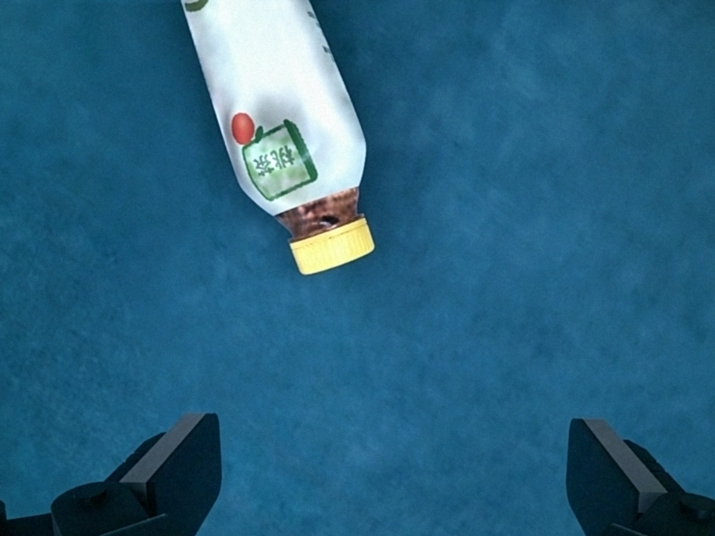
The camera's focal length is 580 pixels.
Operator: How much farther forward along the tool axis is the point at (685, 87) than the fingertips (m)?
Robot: Something like 0.201 metres.
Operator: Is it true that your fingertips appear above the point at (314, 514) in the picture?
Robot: Yep.
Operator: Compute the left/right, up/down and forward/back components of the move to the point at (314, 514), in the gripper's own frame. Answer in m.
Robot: Shift 0.051 metres to the left, 0.138 metres down and 0.193 metres forward.
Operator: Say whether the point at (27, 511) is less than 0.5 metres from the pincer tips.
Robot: yep
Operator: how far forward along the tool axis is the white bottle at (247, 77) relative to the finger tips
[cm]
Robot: 12.9 centimetres from the fingertips.
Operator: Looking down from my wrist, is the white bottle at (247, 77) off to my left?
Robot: yep
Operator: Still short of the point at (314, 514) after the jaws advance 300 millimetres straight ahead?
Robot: nope
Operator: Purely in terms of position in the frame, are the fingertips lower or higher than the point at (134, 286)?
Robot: The fingertips are lower in the frame.
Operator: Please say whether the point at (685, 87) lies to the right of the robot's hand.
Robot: yep
